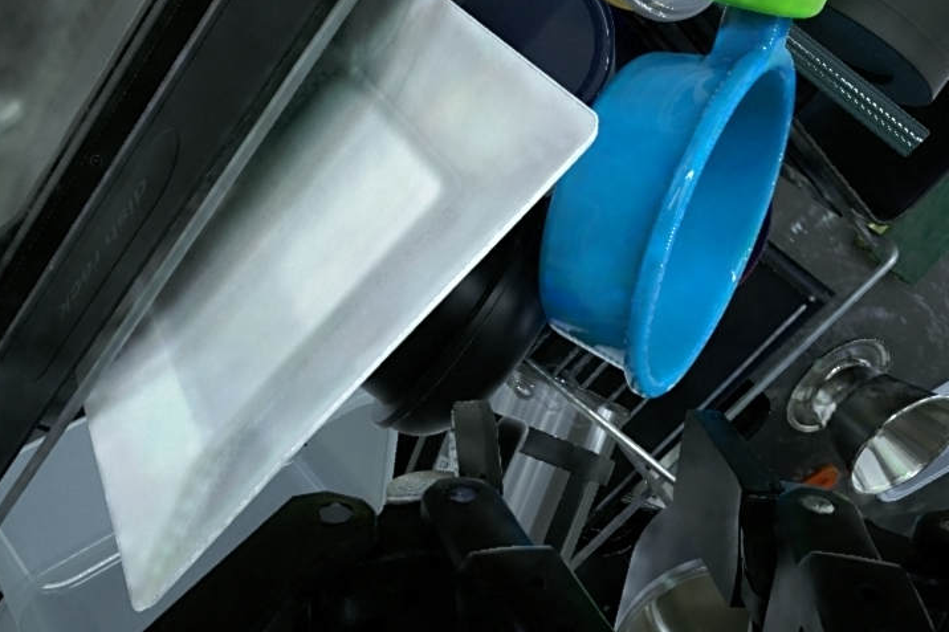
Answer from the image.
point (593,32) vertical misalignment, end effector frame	Up by 3 in.
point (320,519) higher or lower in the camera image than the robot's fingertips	Lower.
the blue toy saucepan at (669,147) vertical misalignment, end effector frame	Up by 2 in.
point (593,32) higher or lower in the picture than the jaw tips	Higher.
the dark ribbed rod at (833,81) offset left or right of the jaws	Right by 4 in.
